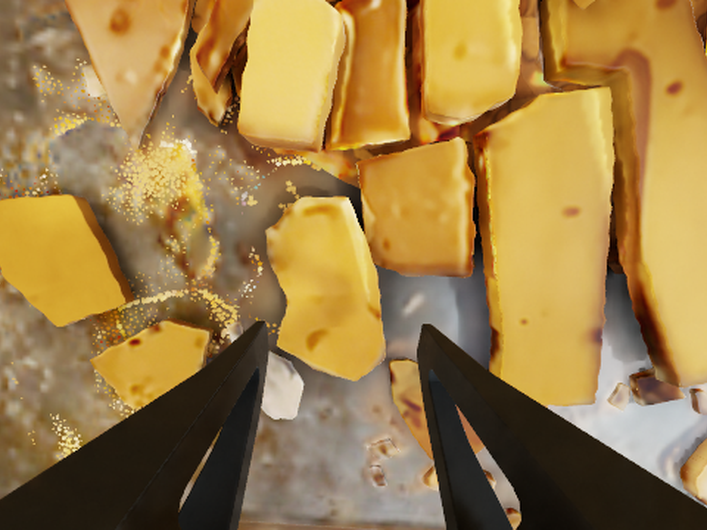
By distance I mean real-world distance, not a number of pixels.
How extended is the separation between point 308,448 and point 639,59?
0.687 feet

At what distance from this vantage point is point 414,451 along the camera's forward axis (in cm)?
17.1

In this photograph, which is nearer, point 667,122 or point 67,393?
point 667,122

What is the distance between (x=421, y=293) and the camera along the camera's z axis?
0.162 m

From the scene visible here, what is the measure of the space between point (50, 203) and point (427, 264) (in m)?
0.156

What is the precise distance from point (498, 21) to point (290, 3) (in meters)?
0.069

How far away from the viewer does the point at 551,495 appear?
0.050m

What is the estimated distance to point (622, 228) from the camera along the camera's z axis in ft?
0.474

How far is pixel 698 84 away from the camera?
0.406 feet

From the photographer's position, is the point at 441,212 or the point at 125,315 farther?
the point at 125,315

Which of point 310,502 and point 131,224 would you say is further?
point 310,502

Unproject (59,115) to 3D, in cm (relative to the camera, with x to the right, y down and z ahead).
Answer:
(-12.6, -6.4, 14.3)

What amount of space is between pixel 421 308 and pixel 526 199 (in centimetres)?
6.5

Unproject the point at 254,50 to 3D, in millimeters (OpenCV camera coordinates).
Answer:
(-32, -68, 107)

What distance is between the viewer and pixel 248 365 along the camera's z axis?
0.291 feet

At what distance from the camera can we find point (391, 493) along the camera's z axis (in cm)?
17.3

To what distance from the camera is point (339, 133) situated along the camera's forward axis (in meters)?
0.139
